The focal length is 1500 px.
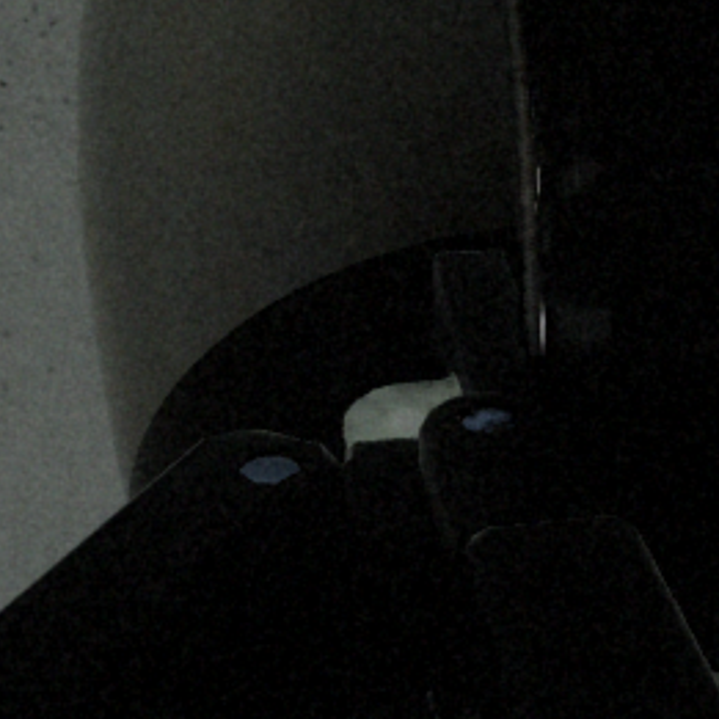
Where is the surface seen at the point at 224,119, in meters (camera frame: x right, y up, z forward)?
(-0.019, 0.034, 0.212)

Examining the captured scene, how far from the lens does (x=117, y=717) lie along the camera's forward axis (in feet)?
0.326

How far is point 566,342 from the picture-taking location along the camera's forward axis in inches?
5.44

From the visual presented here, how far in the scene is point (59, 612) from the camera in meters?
0.104

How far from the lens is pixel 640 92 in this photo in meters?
0.136

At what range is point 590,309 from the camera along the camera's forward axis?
0.449 feet

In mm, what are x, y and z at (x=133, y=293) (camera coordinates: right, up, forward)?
(-33, 10, 220)

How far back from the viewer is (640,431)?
0.140 meters

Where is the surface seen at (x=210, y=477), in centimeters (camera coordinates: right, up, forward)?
(-1.2, -0.9, 11.9)

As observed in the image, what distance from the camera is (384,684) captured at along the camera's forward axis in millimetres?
125

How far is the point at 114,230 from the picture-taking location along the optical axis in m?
0.231

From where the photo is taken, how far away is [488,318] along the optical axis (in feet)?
0.493
